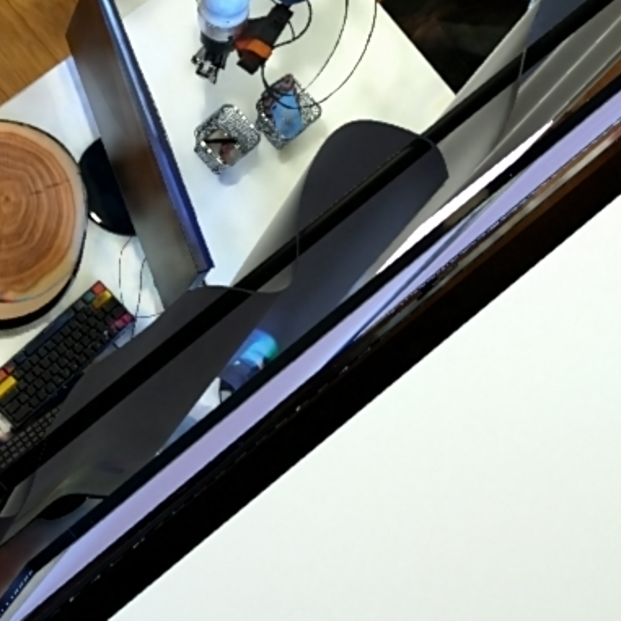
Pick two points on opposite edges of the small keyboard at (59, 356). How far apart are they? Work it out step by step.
Real span ≈ 10.2 cm
Edges: (39, 333), (76, 375)
Span in the image = √((76 - 39)² + (375 - 333)²) = 56 px
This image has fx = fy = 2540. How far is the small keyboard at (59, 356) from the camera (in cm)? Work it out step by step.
Distance from the camera = focal length × real span / span in the image = 2540 × 10.2 / 56 = 462.6 cm
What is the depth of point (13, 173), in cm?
459.0
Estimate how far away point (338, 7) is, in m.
4.915
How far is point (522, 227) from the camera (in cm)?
565.5
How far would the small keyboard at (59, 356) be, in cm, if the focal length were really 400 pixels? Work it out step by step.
Distance from the camera = focal length × real span / span in the image = 400 × 10.2 / 56 = 72.9 cm
